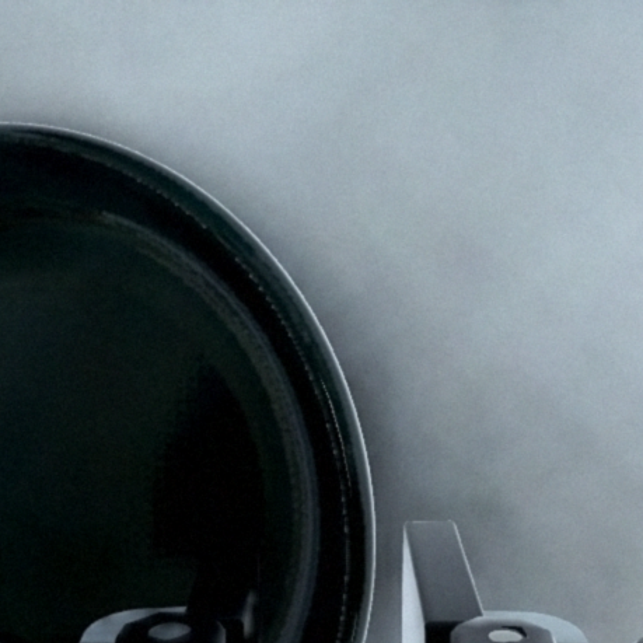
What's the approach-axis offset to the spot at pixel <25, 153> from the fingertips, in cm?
3 cm
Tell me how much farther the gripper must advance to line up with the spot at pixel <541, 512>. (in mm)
15 mm
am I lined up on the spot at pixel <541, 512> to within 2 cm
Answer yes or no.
no
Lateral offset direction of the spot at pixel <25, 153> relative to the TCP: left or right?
left
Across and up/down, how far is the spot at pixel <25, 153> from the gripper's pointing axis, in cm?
5 cm left and 6 cm up
